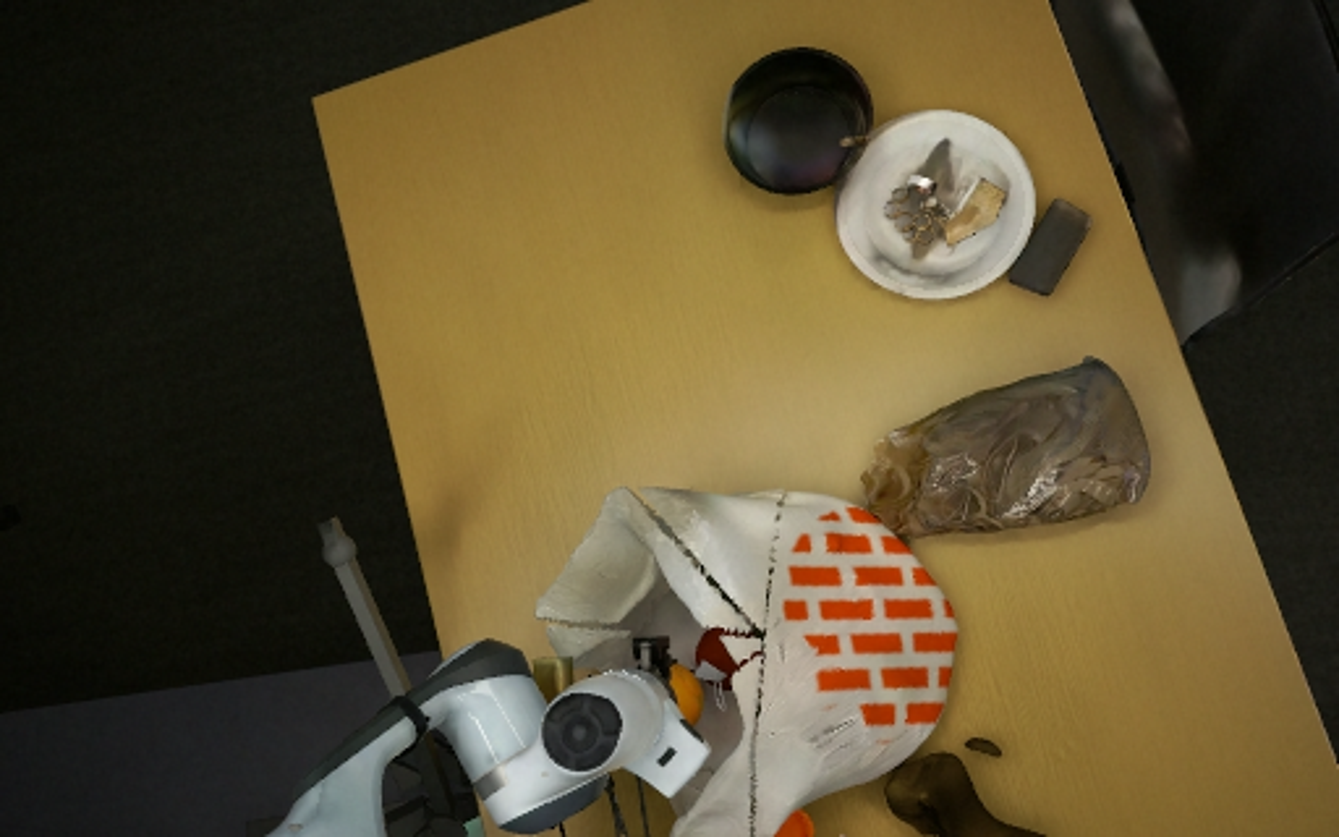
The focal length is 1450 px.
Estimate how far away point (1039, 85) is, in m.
1.715
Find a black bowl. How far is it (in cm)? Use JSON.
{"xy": [804, 126], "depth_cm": 175.3}
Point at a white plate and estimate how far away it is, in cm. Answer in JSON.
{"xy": [885, 158], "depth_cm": 172.4}
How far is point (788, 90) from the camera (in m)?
1.761
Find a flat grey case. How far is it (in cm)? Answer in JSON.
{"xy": [1055, 247], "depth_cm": 165.8}
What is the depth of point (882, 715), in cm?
150.6
